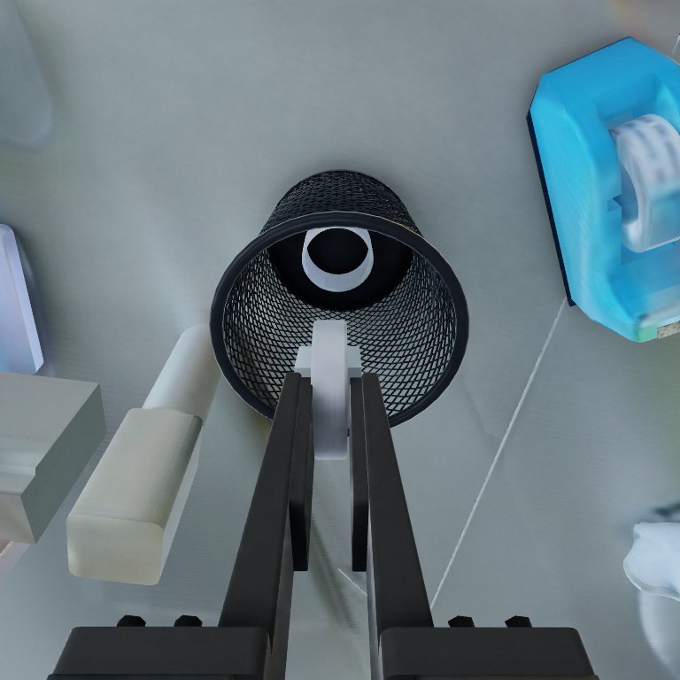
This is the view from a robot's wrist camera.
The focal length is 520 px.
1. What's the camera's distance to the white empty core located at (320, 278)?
0.262 metres
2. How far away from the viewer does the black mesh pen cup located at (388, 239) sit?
0.263 metres
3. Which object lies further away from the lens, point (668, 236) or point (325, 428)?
point (668, 236)
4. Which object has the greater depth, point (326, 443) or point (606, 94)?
point (606, 94)
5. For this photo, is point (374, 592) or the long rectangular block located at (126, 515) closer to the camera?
point (374, 592)
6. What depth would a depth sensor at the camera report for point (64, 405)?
0.199 metres
